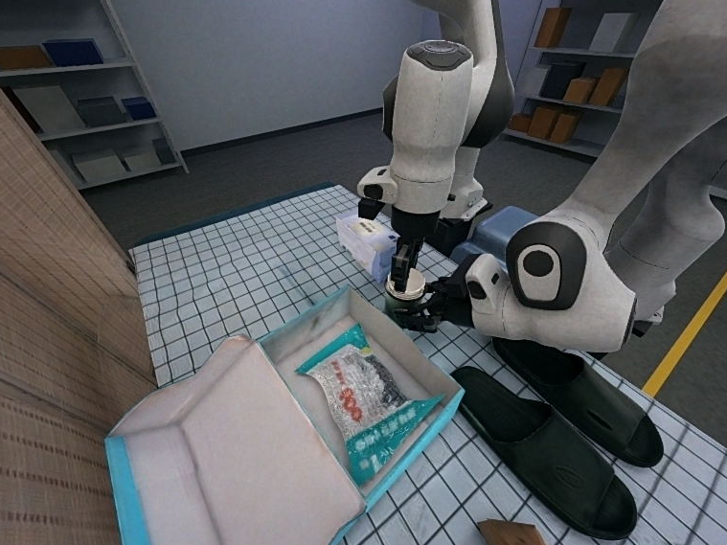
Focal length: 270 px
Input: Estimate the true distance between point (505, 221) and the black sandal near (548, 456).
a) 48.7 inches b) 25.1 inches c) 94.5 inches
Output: b
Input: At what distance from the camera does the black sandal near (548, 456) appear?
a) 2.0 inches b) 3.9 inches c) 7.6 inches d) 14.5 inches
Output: d
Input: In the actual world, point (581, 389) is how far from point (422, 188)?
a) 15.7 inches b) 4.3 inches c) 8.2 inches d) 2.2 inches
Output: a
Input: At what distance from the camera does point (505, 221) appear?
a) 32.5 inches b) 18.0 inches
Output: a
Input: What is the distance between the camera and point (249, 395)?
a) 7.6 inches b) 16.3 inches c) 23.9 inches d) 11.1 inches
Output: b
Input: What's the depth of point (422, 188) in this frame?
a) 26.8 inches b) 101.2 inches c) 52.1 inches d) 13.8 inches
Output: d
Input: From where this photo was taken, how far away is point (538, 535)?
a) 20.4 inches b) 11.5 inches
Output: b
